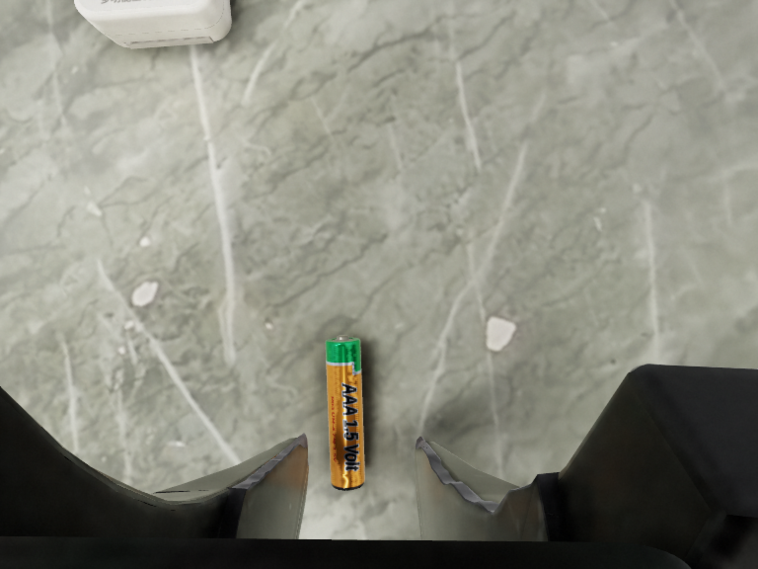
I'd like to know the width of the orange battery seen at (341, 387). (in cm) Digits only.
1.0
